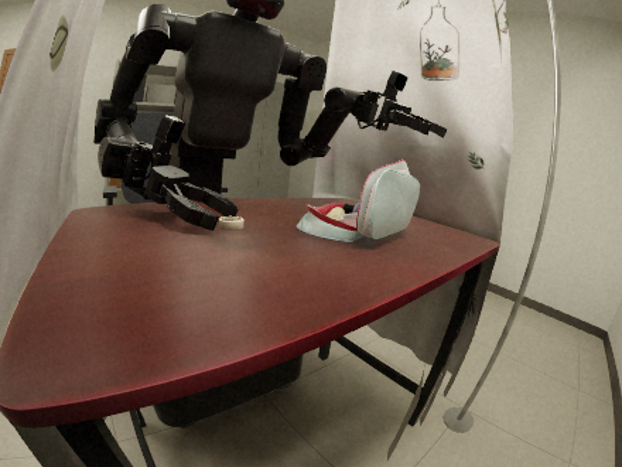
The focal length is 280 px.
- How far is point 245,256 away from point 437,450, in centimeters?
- ~97.8 centimetres
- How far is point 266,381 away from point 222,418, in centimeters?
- ~23.4 centimetres
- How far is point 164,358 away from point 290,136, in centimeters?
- ~84.0 centimetres
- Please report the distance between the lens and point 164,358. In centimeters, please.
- ~15.6 centimetres
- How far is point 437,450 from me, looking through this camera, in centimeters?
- ~70.8 centimetres
